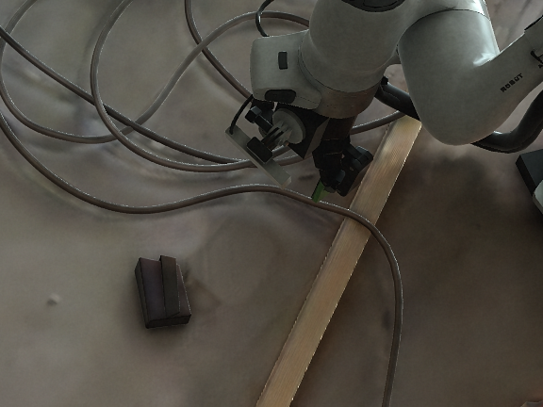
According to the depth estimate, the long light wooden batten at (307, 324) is 2.79 metres from the camera.
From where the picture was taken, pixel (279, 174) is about 2.55 metres away.
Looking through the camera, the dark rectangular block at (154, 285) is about 2.77 metres away.
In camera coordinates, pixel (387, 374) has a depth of 2.79 metres.
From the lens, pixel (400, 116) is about 2.96 metres away.
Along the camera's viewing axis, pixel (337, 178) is 2.68 metres out.
